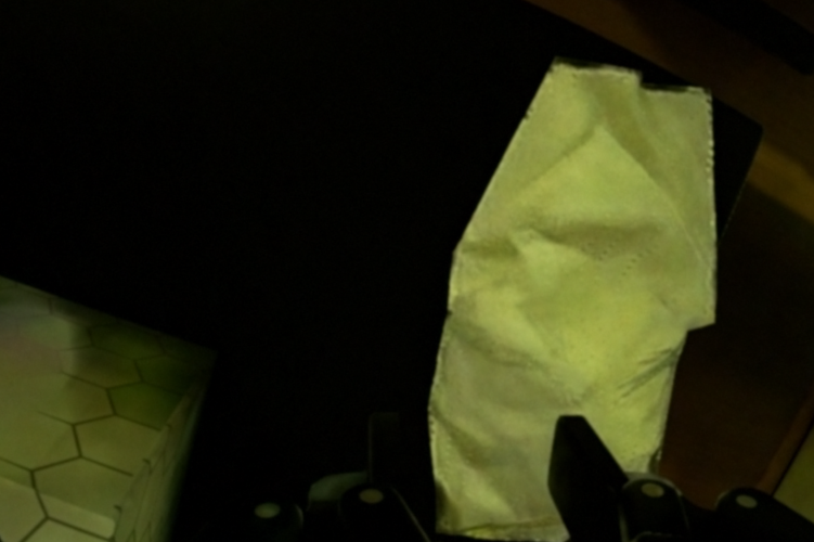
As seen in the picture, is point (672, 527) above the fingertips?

No.

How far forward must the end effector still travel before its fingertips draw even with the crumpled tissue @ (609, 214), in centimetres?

About 9.1 cm.

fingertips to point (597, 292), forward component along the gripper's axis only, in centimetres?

About 9.5 cm.

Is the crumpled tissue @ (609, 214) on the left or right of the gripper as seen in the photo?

Right.

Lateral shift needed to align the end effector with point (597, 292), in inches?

2.5 in right.

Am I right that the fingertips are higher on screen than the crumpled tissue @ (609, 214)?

No.

